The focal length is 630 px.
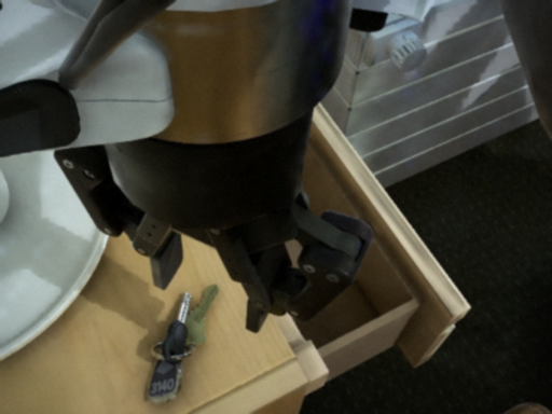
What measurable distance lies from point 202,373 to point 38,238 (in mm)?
156

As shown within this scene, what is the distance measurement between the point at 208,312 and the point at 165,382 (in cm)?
5.9

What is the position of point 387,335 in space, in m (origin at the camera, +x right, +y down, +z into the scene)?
(0.102, 0.117, 0.571)

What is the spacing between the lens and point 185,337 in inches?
16.28

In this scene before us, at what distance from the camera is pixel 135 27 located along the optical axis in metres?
0.089

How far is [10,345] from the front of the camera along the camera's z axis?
1.303ft

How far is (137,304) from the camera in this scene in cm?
43.9

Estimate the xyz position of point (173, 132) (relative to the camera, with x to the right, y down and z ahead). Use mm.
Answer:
(-28, -20, 168)

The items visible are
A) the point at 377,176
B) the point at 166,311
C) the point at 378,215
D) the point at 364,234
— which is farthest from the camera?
the point at 377,176

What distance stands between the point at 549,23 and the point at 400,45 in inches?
29.10

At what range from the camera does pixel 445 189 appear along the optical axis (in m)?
1.390

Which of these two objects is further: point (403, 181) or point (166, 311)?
point (403, 181)

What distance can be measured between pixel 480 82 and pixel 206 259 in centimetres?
73.8

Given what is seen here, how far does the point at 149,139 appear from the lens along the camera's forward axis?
185 millimetres

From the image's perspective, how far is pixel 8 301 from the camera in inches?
16.85

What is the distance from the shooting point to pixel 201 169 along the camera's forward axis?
0.192 m

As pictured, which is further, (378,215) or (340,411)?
(340,411)

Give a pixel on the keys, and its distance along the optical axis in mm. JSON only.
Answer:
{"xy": [168, 383], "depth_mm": 398}
